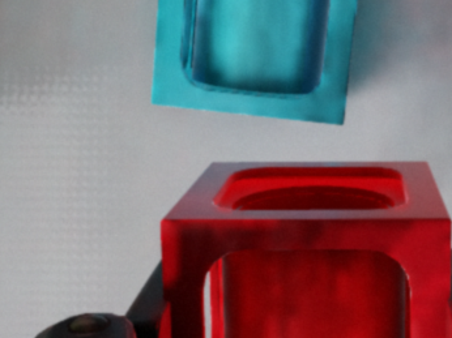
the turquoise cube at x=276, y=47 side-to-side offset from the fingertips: 1.0 centimetres left
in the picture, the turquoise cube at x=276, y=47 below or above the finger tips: above
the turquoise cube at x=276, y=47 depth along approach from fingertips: 4.3 centimetres
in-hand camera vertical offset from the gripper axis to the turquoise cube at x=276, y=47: 4.5 centimetres up
